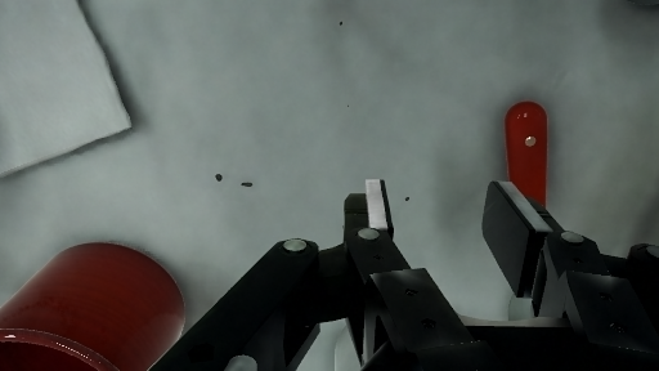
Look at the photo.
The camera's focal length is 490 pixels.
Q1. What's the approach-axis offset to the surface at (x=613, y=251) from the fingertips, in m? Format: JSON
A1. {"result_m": 0.068}

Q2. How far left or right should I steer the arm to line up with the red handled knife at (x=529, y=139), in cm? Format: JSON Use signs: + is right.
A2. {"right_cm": 5.1}

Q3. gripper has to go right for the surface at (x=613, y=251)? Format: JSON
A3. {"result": true}

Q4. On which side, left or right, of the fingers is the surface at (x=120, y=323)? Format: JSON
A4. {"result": "left"}

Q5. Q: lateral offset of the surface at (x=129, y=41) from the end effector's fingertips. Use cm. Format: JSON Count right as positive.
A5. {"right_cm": -12.5}

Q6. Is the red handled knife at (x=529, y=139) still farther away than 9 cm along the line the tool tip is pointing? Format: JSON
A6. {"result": false}

